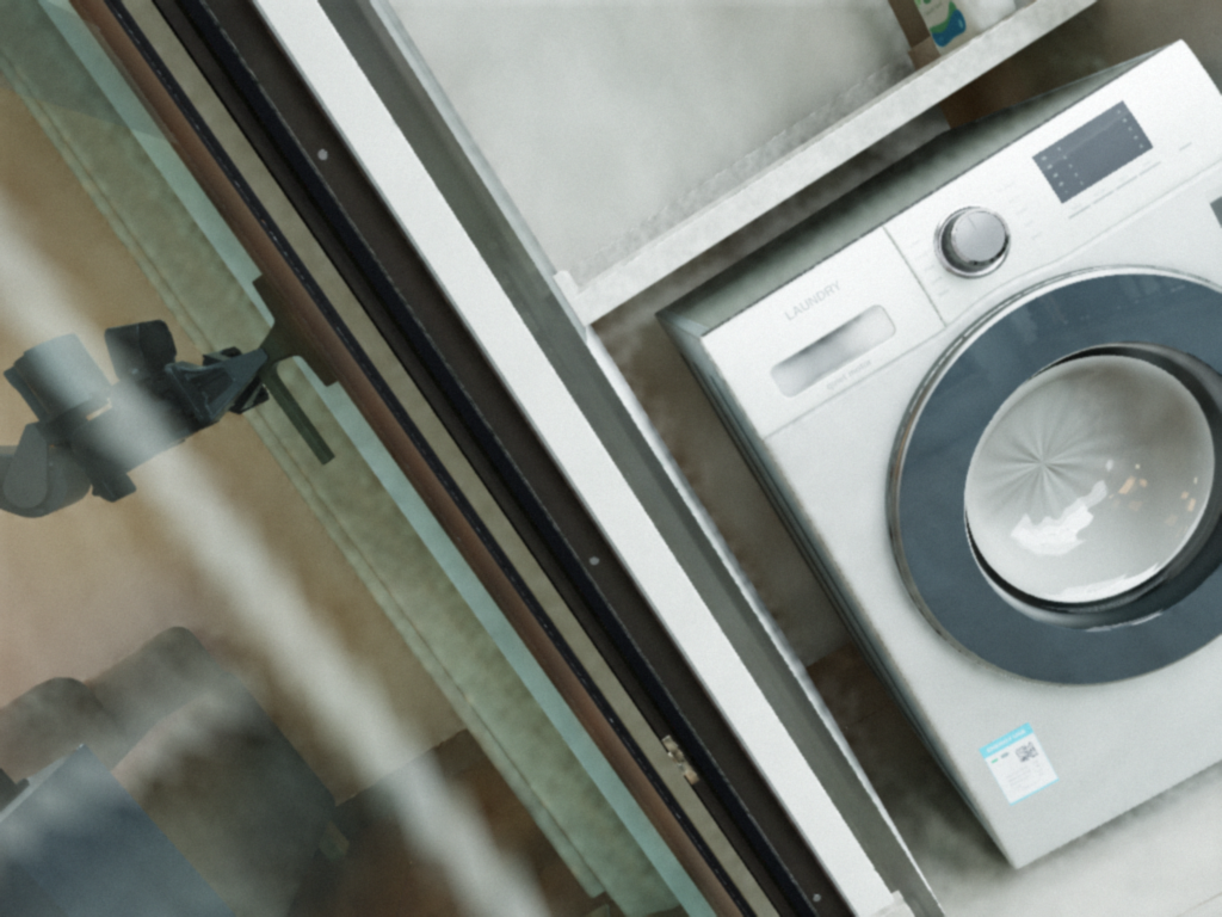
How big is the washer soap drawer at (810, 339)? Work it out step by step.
Physical span ≈ 23.3 cm
Edges: (727, 390), (914, 277)
Span in the image = √((914 − 727)² + (390 − 277)²) = 218 px
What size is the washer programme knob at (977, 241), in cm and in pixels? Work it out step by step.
Physical span ≈ 6.5 cm
Edges: (953, 217), (997, 261)
Span in the image = √((997 − 953)² + (261 − 217)²) = 62 px
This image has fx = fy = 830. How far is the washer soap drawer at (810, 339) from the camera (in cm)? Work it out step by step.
Depth = focal length × physical span ÷ span in the image = 830 × 23.3 ÷ 218 = 88.7 cm
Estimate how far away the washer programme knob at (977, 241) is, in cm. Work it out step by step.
Depth = focal length × physical span ÷ span in the image = 830 × 6.5 ÷ 62 = 87.0 cm
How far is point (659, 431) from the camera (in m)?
1.67
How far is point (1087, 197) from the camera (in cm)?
87.6
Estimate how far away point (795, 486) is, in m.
0.92
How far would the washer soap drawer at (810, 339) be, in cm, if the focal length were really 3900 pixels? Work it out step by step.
Depth = focal length × physical span ÷ span in the image = 3900 × 23.3 ÷ 218 = 416.8 cm
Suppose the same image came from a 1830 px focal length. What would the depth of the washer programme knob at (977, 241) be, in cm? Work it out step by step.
Depth = focal length × physical span ÷ span in the image = 1830 × 6.5 ÷ 62 = 191.9 cm
